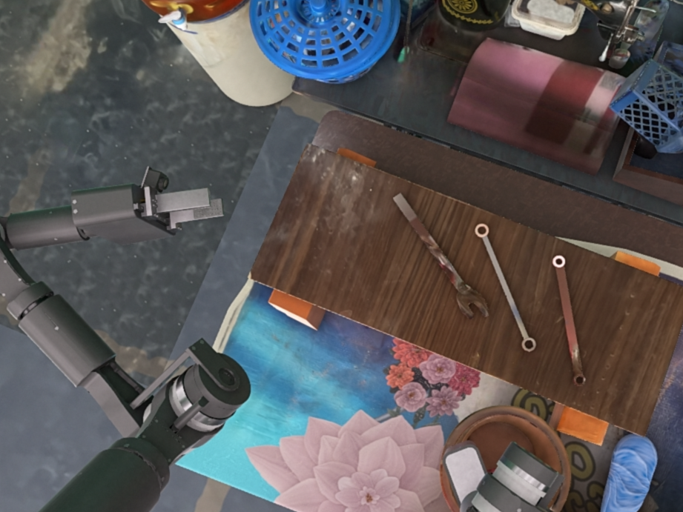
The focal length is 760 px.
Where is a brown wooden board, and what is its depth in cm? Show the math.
Pixel: (351, 213)
Endpoints: (272, 222), (667, 369)
Size in the image = √((667 - 272)² + (369 - 222)²) = 421 px
Real size ≈ 58.8 cm
Depth = focal length × real size / size in the image = 760 × 58.8 / 421 = 106.1 cm
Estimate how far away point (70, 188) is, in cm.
207.1
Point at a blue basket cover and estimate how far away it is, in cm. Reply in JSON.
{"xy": [322, 5], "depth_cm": 112.7}
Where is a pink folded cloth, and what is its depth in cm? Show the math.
Pixel: (496, 86)
Endpoints: (465, 73), (616, 129)
Size in the image = √((616 - 465)² + (129 - 73)²) = 161 px
Real size ≈ 25.8 cm
Depth = focal length × real size / size in the image = 760 × 25.8 / 161 = 121.8 cm
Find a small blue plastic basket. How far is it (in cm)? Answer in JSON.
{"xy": [638, 79], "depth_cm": 106.8}
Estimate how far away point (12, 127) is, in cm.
210.3
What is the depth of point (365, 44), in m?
1.159
